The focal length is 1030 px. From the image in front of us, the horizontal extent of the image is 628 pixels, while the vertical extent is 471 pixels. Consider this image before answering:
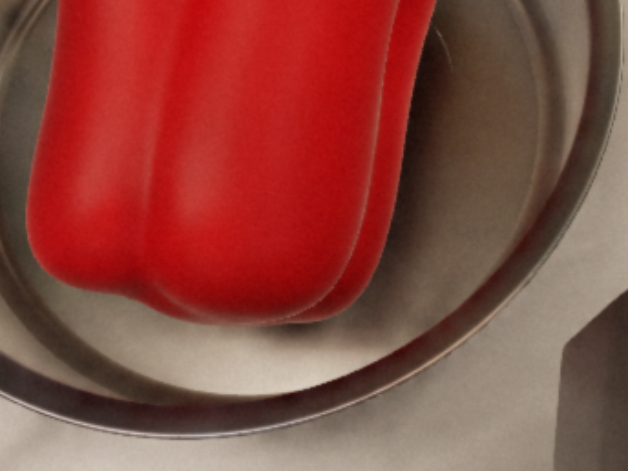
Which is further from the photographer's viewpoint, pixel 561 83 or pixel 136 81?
pixel 561 83

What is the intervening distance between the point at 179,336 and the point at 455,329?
0.05 meters

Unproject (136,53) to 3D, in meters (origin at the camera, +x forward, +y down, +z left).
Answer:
(0.109, -0.019, 0.019)

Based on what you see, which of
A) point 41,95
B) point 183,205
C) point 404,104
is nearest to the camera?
point 183,205

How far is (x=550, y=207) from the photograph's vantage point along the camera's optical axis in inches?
4.40

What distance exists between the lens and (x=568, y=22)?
13.3 cm

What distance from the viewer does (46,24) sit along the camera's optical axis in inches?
6.34

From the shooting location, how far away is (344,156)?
11.1 centimetres

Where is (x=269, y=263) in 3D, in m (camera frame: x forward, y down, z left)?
(0.106, 0.003, 0.004)

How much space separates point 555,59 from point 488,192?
22 millimetres

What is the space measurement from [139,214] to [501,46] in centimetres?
6.6

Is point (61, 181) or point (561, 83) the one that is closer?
point (61, 181)

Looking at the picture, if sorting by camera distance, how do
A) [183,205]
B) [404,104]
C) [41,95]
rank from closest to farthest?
[183,205] < [404,104] < [41,95]

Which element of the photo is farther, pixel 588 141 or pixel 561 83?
pixel 561 83

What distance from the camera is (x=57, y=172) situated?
11.0cm

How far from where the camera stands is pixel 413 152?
0.14 meters

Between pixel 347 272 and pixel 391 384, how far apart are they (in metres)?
0.02

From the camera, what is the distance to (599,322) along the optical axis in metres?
0.06

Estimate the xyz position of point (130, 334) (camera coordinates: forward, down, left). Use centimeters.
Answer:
(14.5, 1.3, 2.5)

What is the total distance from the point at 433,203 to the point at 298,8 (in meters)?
0.04

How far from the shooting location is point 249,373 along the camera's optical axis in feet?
0.46

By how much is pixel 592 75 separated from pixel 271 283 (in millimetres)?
44

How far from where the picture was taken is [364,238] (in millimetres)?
121
